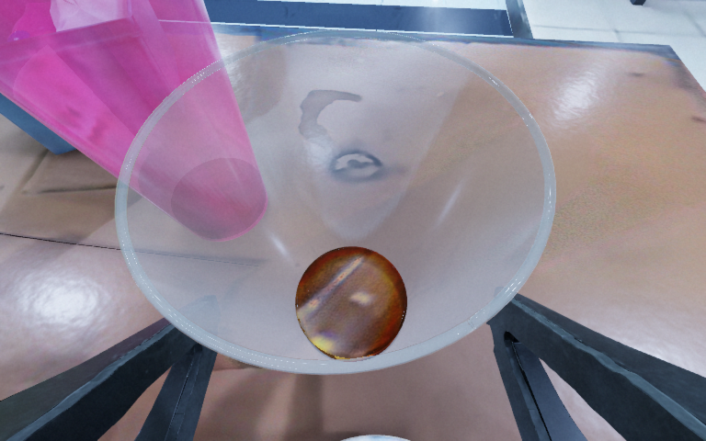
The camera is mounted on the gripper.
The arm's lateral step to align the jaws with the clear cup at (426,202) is 2.9 centimetres to the right.
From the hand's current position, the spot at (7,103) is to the left.
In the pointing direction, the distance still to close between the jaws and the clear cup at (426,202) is 3.2 centimetres.
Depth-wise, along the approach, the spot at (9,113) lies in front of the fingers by 15.3 centimetres.
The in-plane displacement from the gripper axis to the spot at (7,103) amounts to 24.1 centimetres to the left and 4.4 centimetres up.
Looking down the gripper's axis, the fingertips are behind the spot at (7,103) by 15.1 centimetres.
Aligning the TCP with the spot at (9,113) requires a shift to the left.
